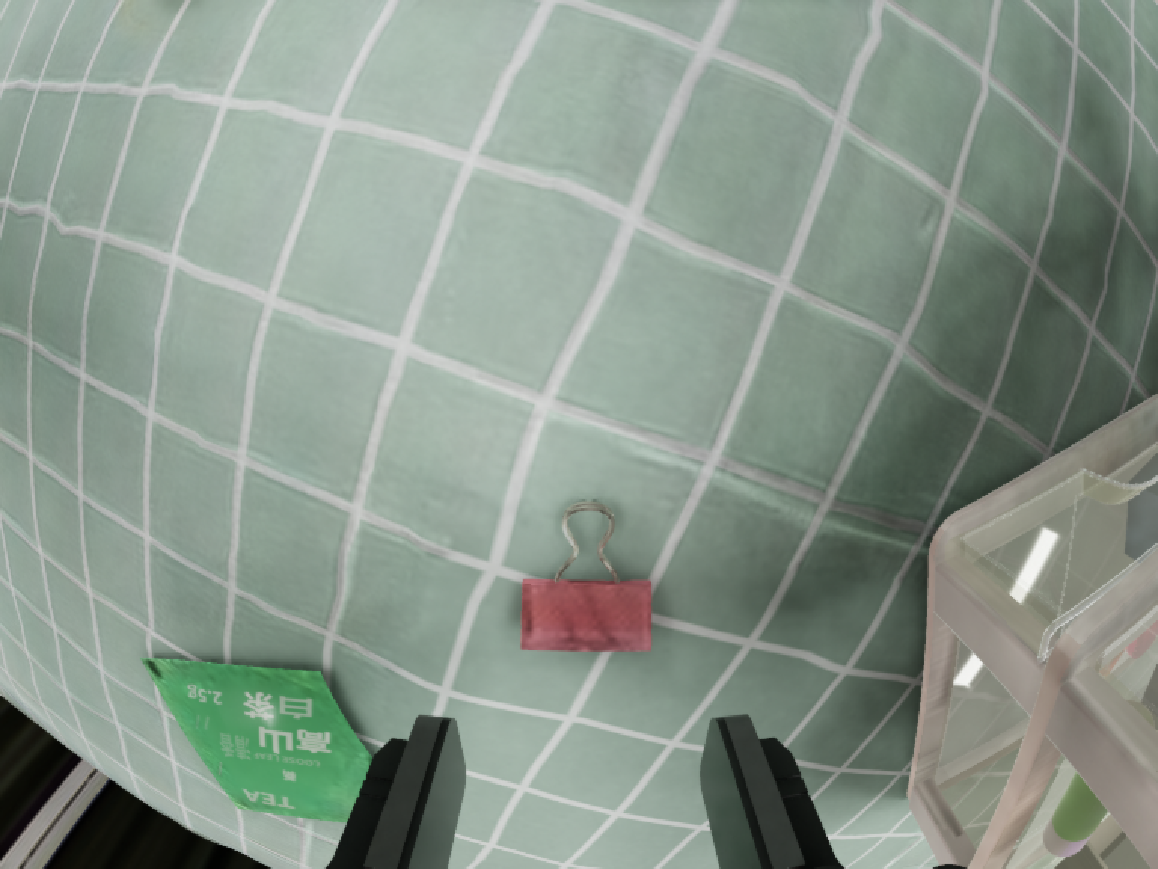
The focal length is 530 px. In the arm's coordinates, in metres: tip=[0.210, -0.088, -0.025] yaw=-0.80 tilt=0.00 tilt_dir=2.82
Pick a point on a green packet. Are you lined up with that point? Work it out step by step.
Green packet: pixel (276, 752)
Where the gripper would land: (583, 637)
Offset right in the picture ≈ -0.115 m
Offset up in the picture ≈ -0.071 m
Picture right, in the arm's axes = (cos(yaw), sin(yaw)) = (cos(-0.80), sin(-0.80)) = (0.697, -0.717)
Picture up, in the arm's axes = (-sin(yaw), cos(yaw)) = (0.717, 0.697)
Move = offset right × picture right + offset up × picture up = -0.115 × (0.697, -0.717) + (-0.071) × (0.717, 0.697) = (-0.131, 0.033) m
Target = tip + move = (0.210, -0.088) + (-0.131, 0.033) = (0.079, -0.055) m
Distance to move = √((-0.131)² + 0.033²) = 0.135 m
Lined up (within 0.02 m)? 0.135 ≥ 0.02, so no
